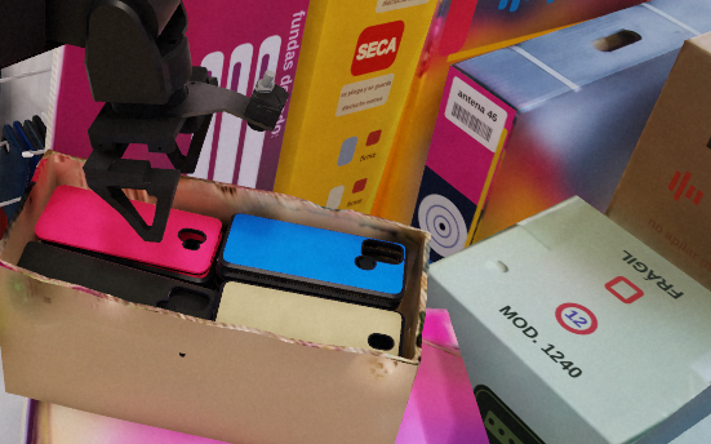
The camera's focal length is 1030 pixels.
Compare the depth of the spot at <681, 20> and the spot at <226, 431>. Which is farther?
The spot at <681, 20>.
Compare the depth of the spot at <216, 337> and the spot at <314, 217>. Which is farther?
The spot at <314, 217>.
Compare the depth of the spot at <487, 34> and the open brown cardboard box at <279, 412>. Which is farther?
The spot at <487, 34>.
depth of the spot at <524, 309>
1248 millimetres.
